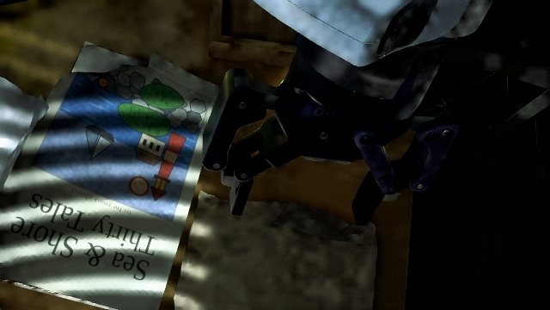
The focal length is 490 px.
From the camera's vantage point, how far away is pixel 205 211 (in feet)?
1.313

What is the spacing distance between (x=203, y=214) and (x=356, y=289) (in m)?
0.140

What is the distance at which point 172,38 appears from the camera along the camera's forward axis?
1.511 feet

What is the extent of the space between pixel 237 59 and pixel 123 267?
0.221 m

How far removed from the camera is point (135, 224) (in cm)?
36.0

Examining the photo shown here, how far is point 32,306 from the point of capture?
0.347 m

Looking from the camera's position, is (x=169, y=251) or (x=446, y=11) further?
(x=169, y=251)

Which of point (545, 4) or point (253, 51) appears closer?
point (253, 51)

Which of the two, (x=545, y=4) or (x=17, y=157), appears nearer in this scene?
(x=17, y=157)

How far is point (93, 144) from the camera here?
35.8 cm

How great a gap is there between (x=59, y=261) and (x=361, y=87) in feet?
0.757

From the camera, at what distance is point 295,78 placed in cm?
26.1

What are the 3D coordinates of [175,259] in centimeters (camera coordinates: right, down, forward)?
(-7.8, 8.2, 38.5)

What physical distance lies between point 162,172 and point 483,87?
1412mm

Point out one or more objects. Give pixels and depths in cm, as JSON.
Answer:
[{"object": "wooden tray", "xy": [268, 52], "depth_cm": 45.8}]

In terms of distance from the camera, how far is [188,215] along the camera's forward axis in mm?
401

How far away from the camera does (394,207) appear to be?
45.4 cm

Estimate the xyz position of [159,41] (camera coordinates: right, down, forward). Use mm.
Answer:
(-107, -105, 456)
